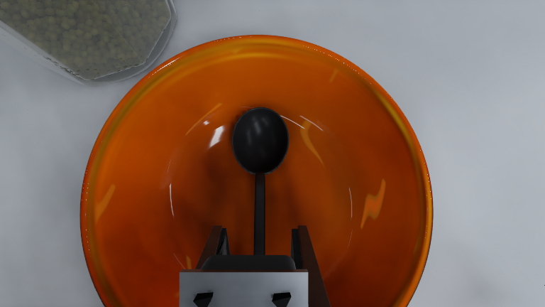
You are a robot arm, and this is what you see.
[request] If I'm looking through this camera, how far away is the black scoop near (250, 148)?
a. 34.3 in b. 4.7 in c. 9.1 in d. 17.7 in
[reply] c
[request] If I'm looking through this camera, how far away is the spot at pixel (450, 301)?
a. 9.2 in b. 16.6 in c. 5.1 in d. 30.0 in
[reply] a
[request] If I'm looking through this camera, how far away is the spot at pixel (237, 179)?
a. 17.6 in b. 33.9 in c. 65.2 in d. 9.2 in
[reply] d
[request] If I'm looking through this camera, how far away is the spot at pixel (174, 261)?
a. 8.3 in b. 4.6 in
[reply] a
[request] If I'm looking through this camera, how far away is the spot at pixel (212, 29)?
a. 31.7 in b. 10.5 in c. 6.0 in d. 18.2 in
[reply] b
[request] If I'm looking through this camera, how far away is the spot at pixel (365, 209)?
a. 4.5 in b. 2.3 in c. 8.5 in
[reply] c
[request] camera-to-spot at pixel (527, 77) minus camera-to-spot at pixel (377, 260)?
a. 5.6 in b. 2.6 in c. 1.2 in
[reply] b
